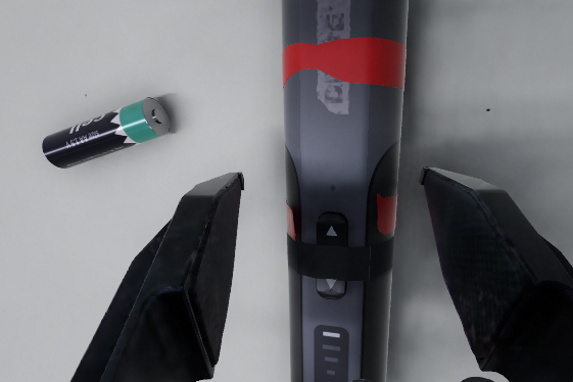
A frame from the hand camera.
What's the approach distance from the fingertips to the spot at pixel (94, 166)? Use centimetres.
3.9 centimetres.
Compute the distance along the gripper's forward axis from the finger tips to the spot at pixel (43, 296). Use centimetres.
2.0 centimetres.
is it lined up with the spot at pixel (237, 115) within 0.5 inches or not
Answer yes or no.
No.
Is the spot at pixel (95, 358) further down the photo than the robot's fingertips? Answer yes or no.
Yes.
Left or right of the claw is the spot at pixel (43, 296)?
Left.
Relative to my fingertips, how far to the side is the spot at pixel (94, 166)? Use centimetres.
Left: 9.6 centimetres.
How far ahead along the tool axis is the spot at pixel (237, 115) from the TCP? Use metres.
0.033 metres.
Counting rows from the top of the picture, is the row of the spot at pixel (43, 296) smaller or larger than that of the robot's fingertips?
Larger.
